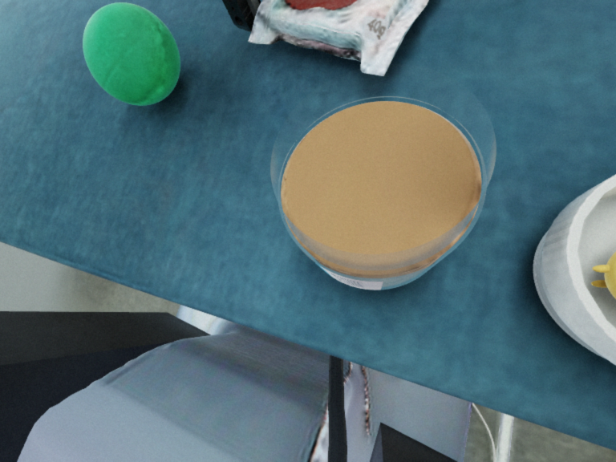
Please report the distance between the lens and the green ball located at (124, 32). (Unit: cm) Looks like 15.7 centimeters.
Which lies at the greater depth: the point at (354, 38) or the clear jar located at (354, 206)? The point at (354, 38) lies farther out.
Need to know if the point at (601, 244) is further from the camera than the point at (10, 451). Reply YES or NO. NO
Of the point at (32, 399) and the point at (407, 444), which is a longer way from the camera? It's the point at (407, 444).
How far are the green ball located at (124, 32) and the clear jar located at (354, 206) from each other in cm? It comes to 18.1 centimeters.
Less than 21 centimeters from the camera: is that where the point at (447, 151) is? Reply YES or NO. YES
Between the point at (10, 451) and the point at (601, 244), what's the distance in cm? ~50.1 centimeters
Tell me the distance between the camera and the point at (459, 218). (Unit: cm) Looks like 9.0 centimeters.
